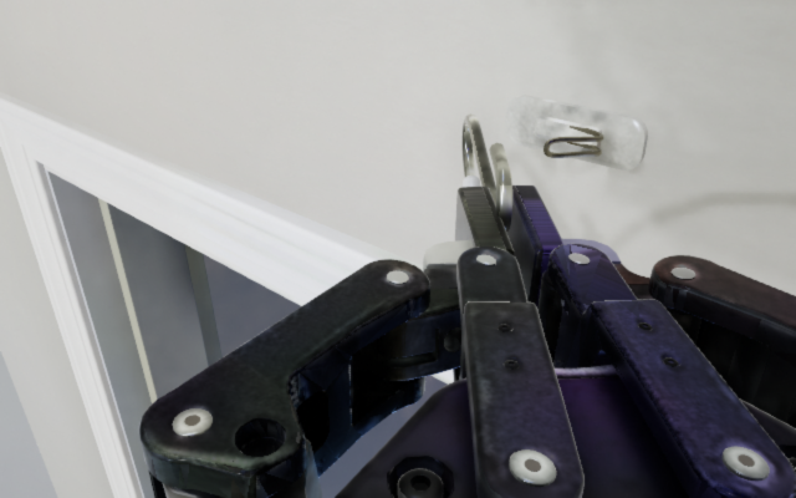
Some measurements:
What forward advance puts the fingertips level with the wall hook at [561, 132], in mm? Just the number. 58
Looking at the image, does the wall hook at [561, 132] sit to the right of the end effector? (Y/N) Y
